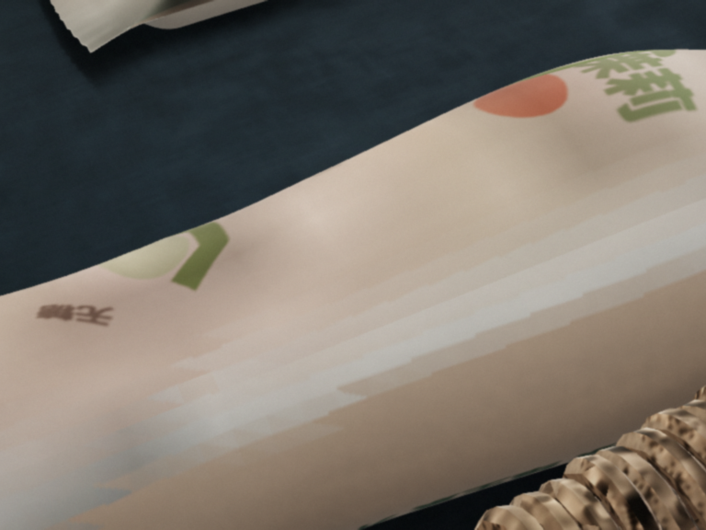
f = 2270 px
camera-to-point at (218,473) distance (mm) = 341
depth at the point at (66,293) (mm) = 350
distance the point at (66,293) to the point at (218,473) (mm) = 37
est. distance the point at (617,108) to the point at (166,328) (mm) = 82
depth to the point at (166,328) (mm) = 343
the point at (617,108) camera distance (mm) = 364
